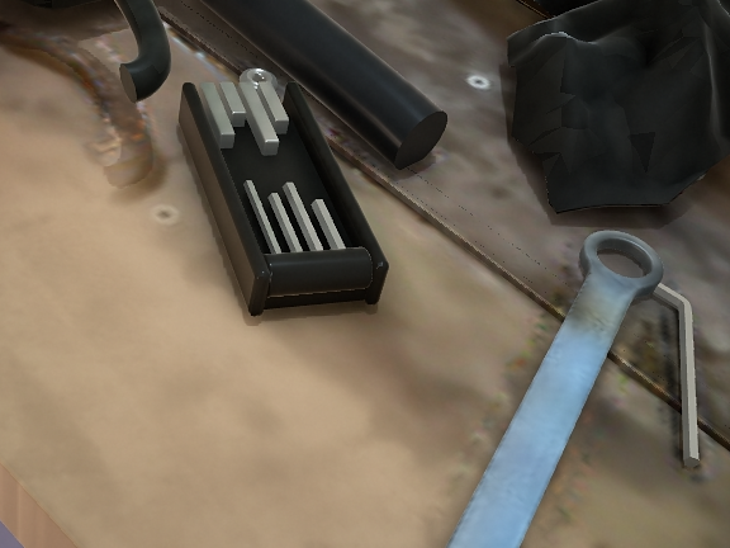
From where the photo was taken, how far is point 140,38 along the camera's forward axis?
0.990 feet

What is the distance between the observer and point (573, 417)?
10.61 inches

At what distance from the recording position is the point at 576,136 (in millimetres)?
336

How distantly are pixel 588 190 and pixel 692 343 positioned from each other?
6.1 centimetres

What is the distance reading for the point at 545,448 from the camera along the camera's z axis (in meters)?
0.260

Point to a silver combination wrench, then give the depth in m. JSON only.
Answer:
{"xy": [602, 292], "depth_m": 0.308}

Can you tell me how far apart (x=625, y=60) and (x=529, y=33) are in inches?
1.44

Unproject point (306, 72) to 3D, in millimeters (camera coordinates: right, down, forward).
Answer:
(-18, -63, 343)

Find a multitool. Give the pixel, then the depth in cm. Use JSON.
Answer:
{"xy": [285, 261], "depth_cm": 27.5}

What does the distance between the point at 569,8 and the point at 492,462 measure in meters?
0.226

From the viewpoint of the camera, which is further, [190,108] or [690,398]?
[190,108]

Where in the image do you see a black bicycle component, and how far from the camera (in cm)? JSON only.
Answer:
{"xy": [402, 105], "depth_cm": 32.9}

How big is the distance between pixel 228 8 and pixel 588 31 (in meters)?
0.127

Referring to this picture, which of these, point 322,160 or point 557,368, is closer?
point 557,368

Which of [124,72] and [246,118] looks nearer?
[124,72]

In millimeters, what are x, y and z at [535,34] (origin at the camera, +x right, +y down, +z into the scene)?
(59, -82, 378)

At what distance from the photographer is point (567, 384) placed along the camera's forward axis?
0.278 m

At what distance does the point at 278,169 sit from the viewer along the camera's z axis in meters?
0.313

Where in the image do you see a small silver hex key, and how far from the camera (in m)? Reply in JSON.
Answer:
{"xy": [686, 310], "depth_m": 0.312}

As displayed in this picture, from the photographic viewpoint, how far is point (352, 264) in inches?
11.08

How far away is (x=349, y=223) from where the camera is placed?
29.7 centimetres
